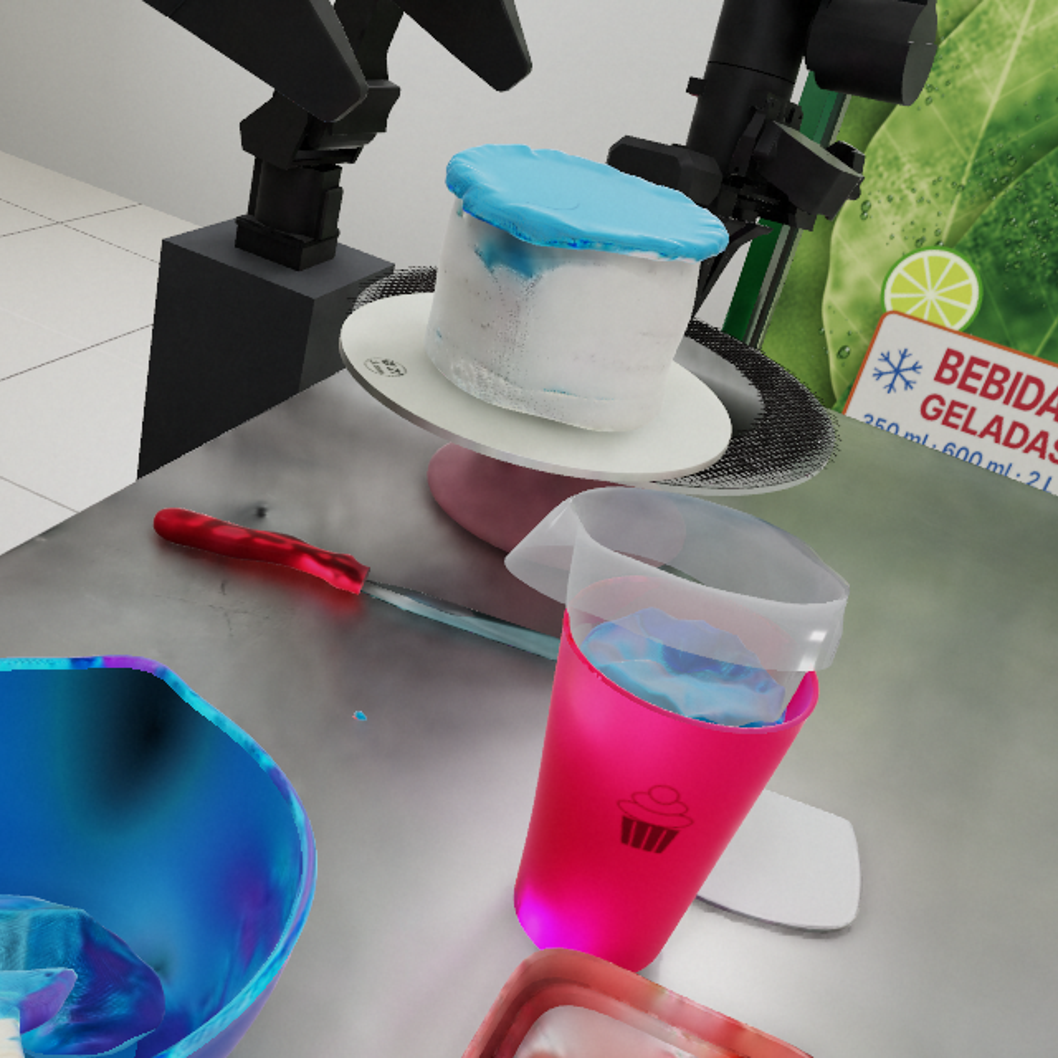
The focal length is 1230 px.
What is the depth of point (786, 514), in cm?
82.9
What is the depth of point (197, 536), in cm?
60.6
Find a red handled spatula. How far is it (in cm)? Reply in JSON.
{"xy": [281, 546], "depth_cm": 61.1}
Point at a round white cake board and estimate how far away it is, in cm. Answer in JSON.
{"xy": [445, 409], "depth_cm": 58.2}
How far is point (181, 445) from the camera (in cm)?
105.3
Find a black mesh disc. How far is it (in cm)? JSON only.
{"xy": [749, 419], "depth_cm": 68.9}
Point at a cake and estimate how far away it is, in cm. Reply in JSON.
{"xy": [526, 309], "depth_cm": 57.4}
